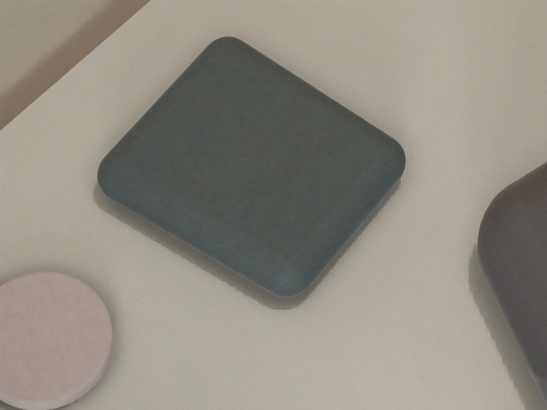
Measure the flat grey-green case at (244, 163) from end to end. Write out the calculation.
Actual size ≈ 11.7 cm
Endpoints: (153, 104), (353, 234)
Size in pixels = √((353 − 153)² + (234 − 104)²) = 239 px
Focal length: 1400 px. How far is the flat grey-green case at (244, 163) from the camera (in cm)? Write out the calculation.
Distance from the camera = focal length × actual size / size in pixels = 1400 × 11.7 / 239 = 68.5 cm
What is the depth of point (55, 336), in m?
0.646
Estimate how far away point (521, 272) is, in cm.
61.7
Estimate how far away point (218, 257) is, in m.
0.656
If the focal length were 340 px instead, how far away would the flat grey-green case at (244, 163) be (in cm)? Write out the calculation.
Distance from the camera = focal length × actual size / size in pixels = 340 × 11.7 / 239 = 16.6 cm
